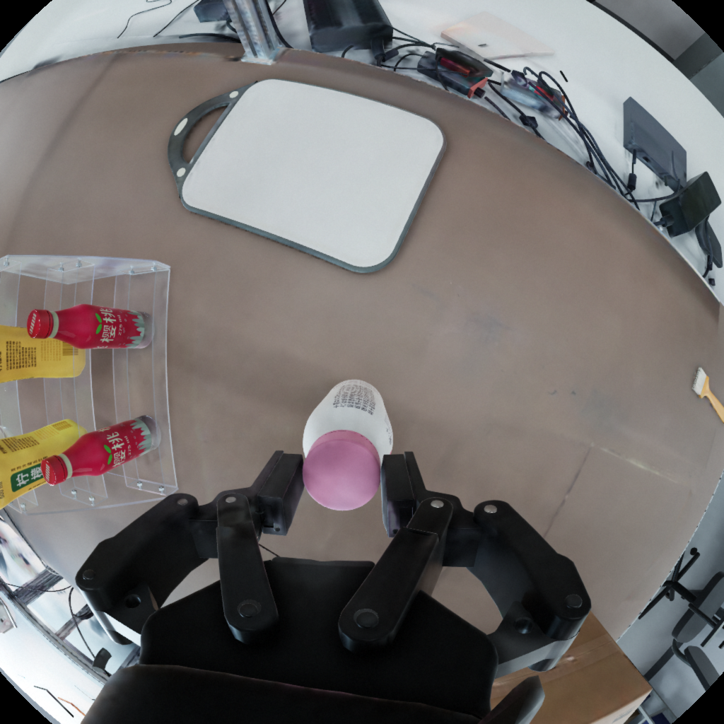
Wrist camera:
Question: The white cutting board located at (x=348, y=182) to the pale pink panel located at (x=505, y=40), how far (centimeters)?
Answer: Best guess: 45.8 cm.

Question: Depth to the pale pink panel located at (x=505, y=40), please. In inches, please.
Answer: It's 13.7 in away.

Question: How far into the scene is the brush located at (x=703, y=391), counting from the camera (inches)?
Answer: I'd estimate 14.2 in.

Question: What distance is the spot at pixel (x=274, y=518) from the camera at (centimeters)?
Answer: I'd say 12.0 cm.

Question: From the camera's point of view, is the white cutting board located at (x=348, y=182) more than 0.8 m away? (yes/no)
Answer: No.

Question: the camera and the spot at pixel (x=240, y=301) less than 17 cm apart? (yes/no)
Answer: No.

